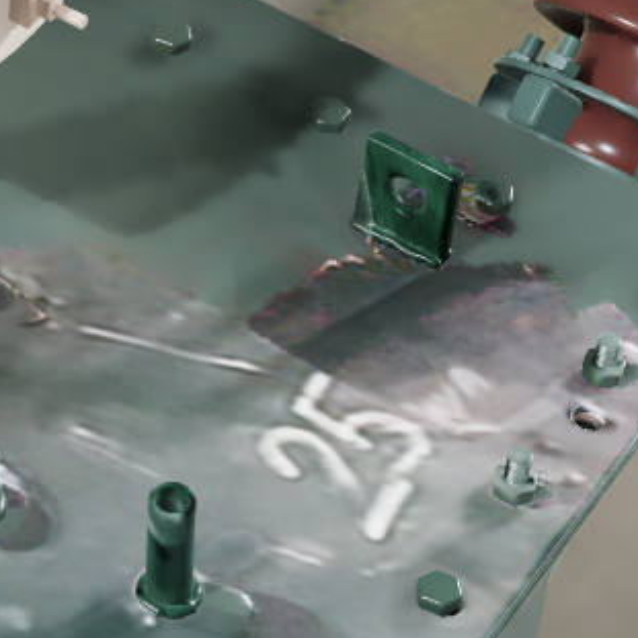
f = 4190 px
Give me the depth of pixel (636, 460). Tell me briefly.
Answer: 2.60 metres or so.
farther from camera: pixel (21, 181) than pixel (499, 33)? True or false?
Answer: false
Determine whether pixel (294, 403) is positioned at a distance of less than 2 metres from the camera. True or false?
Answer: true
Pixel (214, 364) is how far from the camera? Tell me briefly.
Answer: It's about 1.57 metres away.
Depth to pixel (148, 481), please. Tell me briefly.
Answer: 1.53 metres, roughly.
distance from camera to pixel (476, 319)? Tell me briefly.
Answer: Roughly 1.61 metres.
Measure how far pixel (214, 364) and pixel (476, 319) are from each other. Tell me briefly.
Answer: I'd say 0.11 metres.
